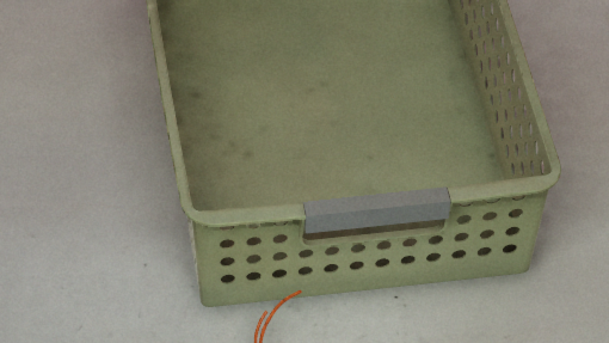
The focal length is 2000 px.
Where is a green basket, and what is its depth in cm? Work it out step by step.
Pixel: (278, 202)
Edges: (170, 154), (544, 114)
Apparent span = √((544 − 170)² + (154 − 114)²) = 376 px
True span ≈ 21.0 cm
Depth = focal length × true span ÷ apparent span = 2000 × 21.0 ÷ 376 = 111.7 cm
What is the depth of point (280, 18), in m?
1.29
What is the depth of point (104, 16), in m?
1.29
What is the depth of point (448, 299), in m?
1.14
